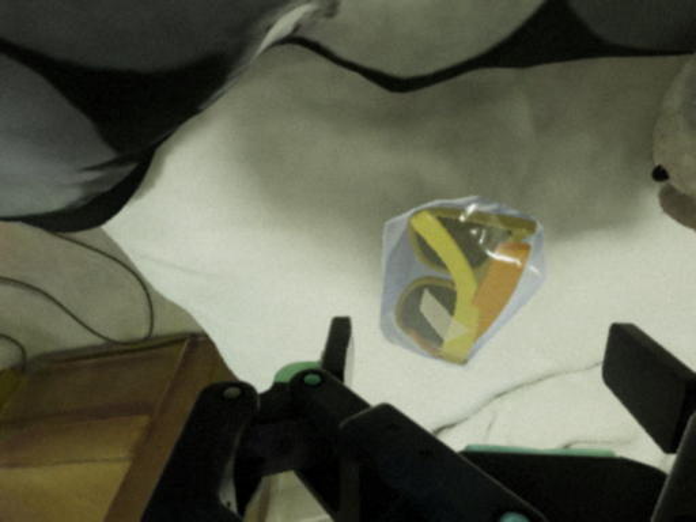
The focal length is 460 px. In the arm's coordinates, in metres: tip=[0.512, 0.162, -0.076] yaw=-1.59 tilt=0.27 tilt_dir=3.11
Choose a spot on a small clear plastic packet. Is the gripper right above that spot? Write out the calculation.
Small clear plastic packet: at (441, 249)
Where the gripper would land: (462, 298)
Gap right in the picture ≈ -0.010 m
Gap up in the picture ≈ 0.023 m
Picture right, in the arm's axes = (cos(yaw), sin(yaw)) = (cos(-1.59), sin(-1.59)) = (-0.019, -1.000)
Picture up, in the arm's axes = (-sin(yaw), cos(yaw)) = (1.000, -0.019)
Move = gap right × picture right + gap up × picture up = -0.010 × (-0.019, -1.000) + 0.023 × (1.000, -0.019) = (0.023, 0.010) m
Target = tip + move = (0.512, 0.162) + (0.023, 0.010) = (0.535, 0.172) m
Distance to move = √(0.023² + 0.010²) = 0.025 m
Lined up (within 0.02 m)? 0.025 ≥ 0.02, so no
